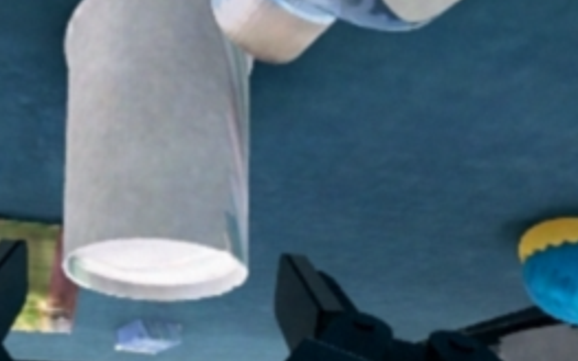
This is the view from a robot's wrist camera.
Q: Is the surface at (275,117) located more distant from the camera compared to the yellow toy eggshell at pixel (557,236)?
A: no
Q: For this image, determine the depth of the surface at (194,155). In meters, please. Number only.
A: 0.118
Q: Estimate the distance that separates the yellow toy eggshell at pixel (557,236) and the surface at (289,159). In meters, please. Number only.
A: 0.169
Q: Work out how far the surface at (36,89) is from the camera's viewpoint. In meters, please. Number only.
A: 0.170
